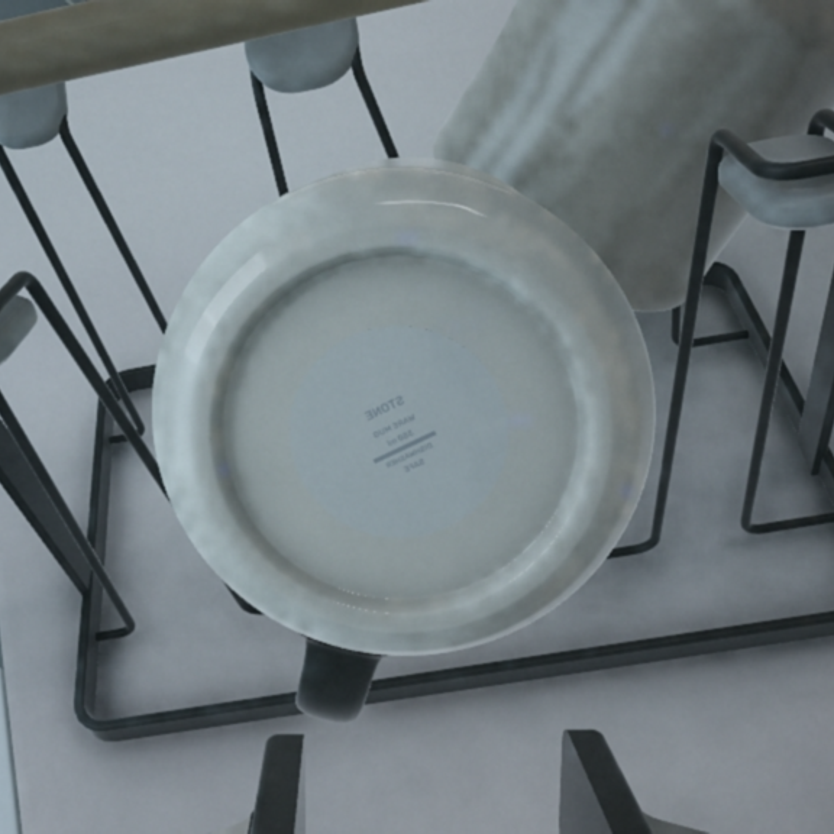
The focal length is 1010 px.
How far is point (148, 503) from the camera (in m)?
0.35
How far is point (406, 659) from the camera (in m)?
0.30
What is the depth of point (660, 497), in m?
0.28
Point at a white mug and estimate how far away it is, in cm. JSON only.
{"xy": [310, 445], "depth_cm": 17.2}
